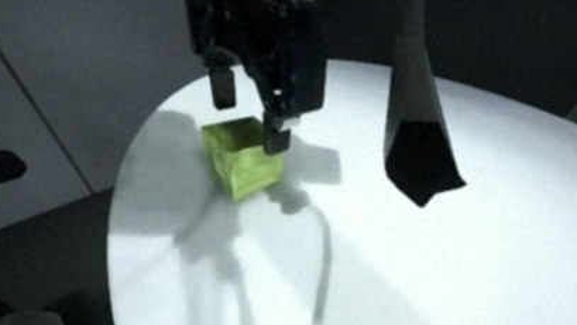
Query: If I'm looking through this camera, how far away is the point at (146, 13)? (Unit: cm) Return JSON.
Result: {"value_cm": 98.6}
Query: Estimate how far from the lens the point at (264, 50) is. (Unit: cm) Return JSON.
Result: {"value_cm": 15.3}
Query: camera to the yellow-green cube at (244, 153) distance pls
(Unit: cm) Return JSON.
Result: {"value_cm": 19.4}
